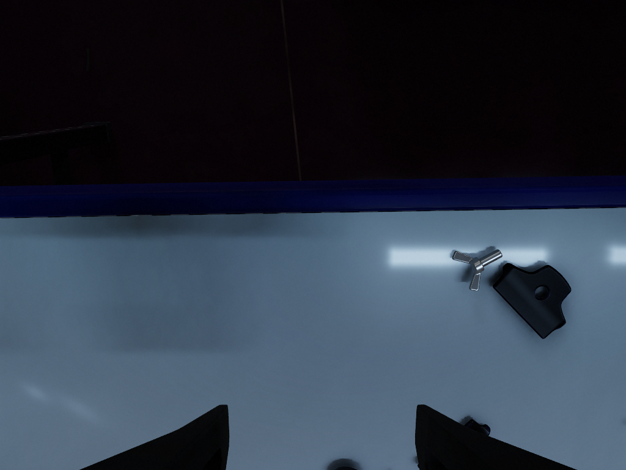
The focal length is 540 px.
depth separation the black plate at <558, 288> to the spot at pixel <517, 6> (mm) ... 690
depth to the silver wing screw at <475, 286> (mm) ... 290
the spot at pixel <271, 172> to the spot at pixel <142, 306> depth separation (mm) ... 758
